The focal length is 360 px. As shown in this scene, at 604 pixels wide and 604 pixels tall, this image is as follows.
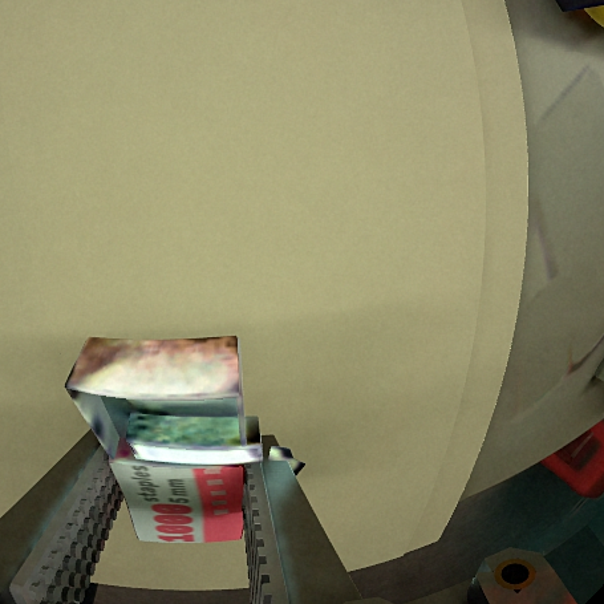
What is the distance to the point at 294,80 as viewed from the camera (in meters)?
0.091

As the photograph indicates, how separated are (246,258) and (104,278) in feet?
0.152

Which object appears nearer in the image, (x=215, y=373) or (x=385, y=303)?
(x=215, y=373)

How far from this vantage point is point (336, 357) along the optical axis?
13.3cm

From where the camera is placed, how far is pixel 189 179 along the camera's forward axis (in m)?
0.097

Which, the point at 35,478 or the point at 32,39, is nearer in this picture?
the point at 32,39

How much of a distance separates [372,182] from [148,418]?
9.1cm

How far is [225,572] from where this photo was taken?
19.7cm

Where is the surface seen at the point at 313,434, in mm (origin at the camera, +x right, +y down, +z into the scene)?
(7, 56, 148)

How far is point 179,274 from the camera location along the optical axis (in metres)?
0.108

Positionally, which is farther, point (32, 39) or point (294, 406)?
point (294, 406)

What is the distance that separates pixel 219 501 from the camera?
8.5cm

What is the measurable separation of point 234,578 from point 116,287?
0.732 feet

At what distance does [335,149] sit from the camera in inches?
4.03

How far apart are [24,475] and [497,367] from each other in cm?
23.8

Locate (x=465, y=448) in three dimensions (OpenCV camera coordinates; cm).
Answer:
(9.4, 8.4, 18.4)

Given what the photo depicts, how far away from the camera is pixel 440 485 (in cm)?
19.5
